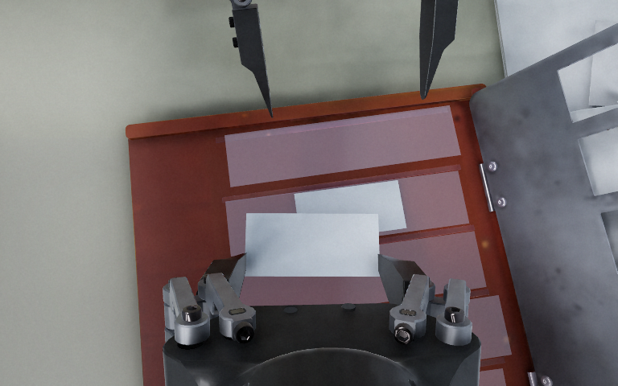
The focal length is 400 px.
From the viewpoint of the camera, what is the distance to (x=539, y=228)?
0.259 meters

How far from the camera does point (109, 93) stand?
31.6 cm

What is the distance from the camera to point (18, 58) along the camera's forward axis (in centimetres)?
32.0

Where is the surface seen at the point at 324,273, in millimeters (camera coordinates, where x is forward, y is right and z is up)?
(224, 9, -45)

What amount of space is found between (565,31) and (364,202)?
226 mm

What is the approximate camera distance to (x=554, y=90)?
25.1cm

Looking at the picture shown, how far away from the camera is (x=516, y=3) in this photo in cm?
33.5

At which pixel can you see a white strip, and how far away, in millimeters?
[278,236], 228 millimeters

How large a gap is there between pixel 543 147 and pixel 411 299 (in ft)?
0.599

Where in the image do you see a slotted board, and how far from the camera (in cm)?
[535, 130], 26.0 cm

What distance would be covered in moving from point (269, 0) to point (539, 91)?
220 millimetres

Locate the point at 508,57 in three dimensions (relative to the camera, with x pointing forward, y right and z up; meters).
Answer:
(0.325, 0.162, 0.110)

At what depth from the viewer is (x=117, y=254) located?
0.958ft

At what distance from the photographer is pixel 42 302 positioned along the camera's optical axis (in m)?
0.284

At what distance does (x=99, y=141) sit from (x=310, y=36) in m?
0.187

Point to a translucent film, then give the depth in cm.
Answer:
(438, 202), 29.0 cm

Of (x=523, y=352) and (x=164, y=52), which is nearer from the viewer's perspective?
(x=523, y=352)

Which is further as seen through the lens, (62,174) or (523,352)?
(62,174)

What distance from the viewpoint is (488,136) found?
0.939 ft

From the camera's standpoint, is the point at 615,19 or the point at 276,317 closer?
the point at 276,317
